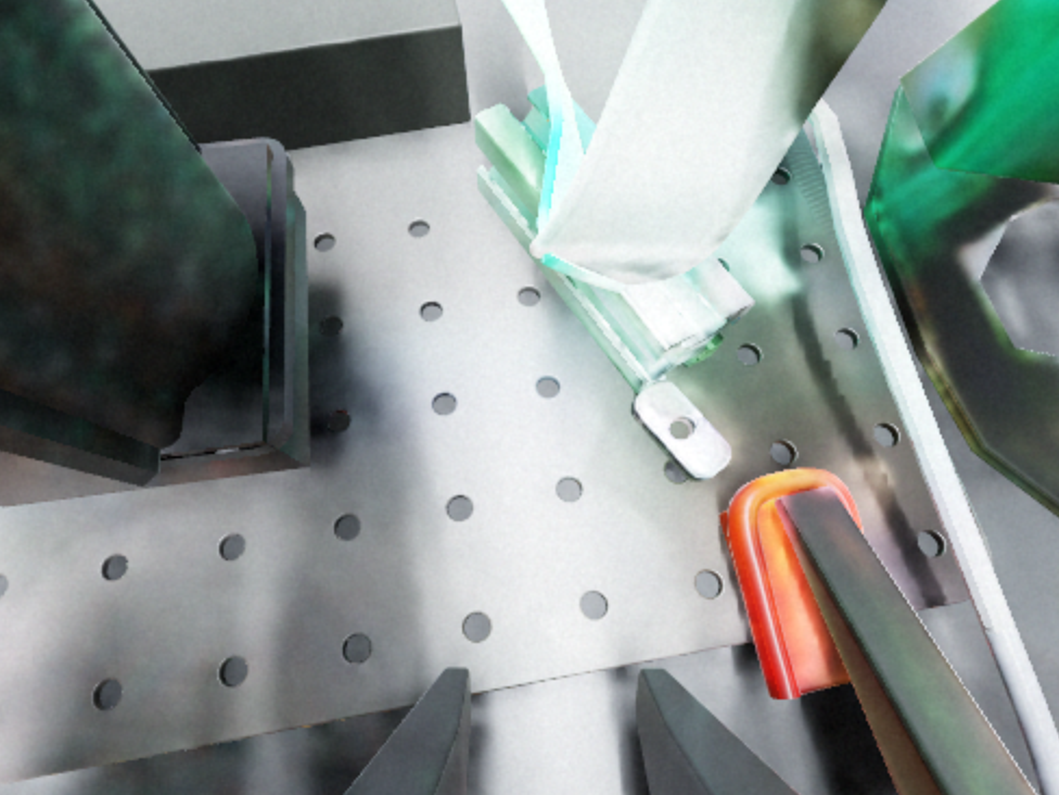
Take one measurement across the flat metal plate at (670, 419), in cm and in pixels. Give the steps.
Physical span ≈ 2.5 cm
Edge pixels: (643, 388), (717, 473)
Span in pixels = sqrt((717 - 643)^2 + (473 - 388)^2) = 113 px
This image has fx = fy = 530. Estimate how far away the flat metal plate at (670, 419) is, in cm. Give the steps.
Distance = focal length * physical span / span in pixels = 530 * 2.5 / 113 = 11.7 cm
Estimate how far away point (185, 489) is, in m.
0.121
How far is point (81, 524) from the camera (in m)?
0.119
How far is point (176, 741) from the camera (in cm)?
10.5
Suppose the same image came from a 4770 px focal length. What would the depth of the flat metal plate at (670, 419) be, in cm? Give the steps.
Distance = focal length * physical span / span in pixels = 4770 * 2.5 / 113 = 105.5 cm
